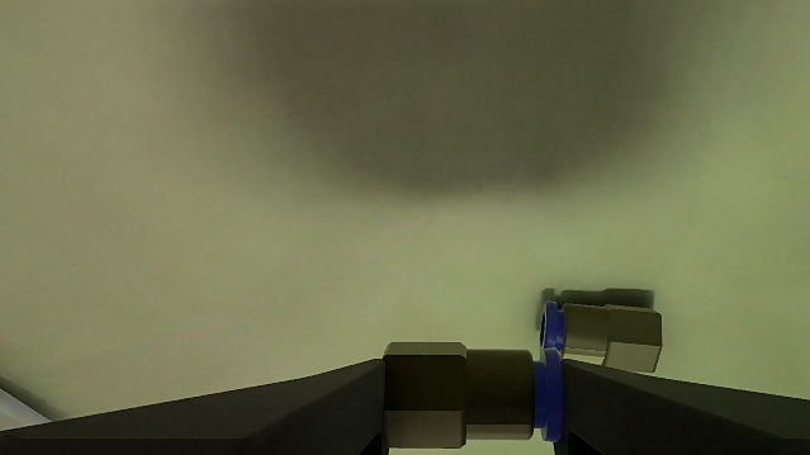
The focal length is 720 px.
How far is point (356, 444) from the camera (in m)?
0.086
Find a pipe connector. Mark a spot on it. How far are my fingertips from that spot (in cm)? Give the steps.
Where the fingertips would meet: pixel (471, 394), depth ≈ 12.3 cm
Pipe connector: pixel (418, 394), depth ≈ 11.2 cm
Ahead = object depth − fingertip depth = 11.2 − 12.3 = -1.1 cm
Right of the fingertips ≈ -0.9 cm
Down from the fingertips ≈ -0.2 cm
Total distance = √(ahead² + right² + down²) = √((-1.1)² + (-0.9)² + (-0.2)²) = 1.4 cm
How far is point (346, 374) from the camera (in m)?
0.091
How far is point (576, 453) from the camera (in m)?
0.109
